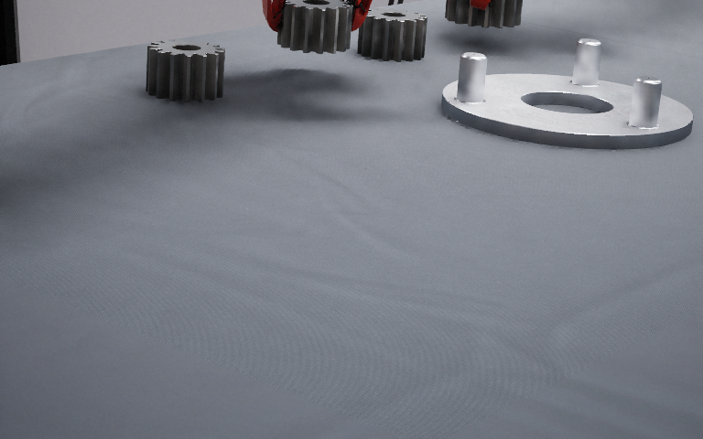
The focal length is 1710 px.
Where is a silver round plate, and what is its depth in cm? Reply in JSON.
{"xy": [624, 126], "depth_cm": 89.8}
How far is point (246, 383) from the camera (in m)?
0.558
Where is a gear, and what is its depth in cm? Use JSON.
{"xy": [405, 42], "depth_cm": 105.2}
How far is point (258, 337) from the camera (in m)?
0.597
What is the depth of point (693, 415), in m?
0.558
